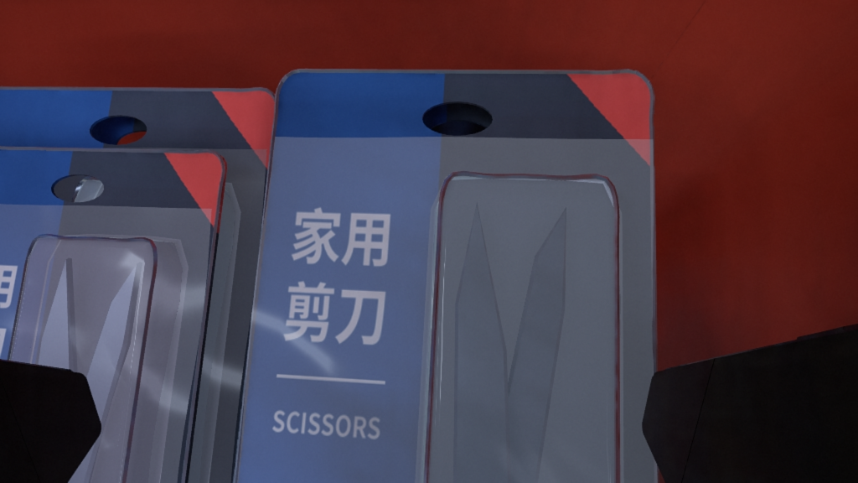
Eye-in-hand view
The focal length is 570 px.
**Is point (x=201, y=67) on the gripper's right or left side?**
Left

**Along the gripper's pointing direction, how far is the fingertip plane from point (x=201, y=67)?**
Approx. 18.1 cm

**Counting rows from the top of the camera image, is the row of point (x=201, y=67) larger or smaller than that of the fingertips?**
Smaller

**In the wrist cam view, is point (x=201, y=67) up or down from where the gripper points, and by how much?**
Up: 2.1 cm

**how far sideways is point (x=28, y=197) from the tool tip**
Left: 9.8 cm

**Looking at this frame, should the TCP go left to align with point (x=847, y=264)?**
No

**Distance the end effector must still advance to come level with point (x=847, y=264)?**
Approx. 4.5 cm

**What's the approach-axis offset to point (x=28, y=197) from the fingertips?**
Approx. 7.2 cm

